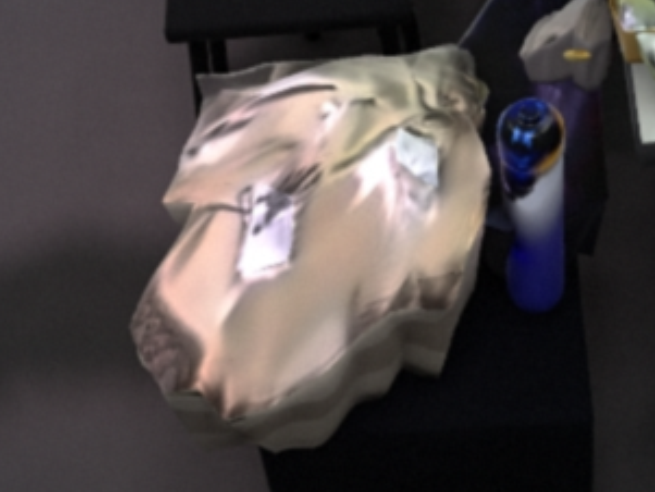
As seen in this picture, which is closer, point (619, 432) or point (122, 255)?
point (619, 432)

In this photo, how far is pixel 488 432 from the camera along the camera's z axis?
7.245 ft

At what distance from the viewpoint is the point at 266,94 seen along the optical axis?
7.390 feet

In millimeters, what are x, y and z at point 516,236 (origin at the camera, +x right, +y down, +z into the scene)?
(218, -11, 2166)

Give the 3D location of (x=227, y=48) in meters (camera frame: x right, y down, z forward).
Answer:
(-0.165, -0.325, 3.079)

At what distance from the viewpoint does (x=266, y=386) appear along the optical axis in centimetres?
200.5

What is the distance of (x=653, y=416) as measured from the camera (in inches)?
101.43

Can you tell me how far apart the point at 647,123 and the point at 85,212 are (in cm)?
120.1

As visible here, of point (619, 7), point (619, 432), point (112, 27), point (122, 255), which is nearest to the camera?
point (619, 7)

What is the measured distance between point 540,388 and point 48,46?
1262 millimetres

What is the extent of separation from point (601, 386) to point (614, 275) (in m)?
0.19

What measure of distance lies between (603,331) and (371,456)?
55.2 cm

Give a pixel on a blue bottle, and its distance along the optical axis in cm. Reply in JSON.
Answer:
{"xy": [532, 194], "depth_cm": 209.4}

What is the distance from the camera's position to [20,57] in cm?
311.9

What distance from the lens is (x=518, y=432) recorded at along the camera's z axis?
7.245 ft

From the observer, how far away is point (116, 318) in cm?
277.1

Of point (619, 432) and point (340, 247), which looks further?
point (619, 432)

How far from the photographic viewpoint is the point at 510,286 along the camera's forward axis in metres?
2.27
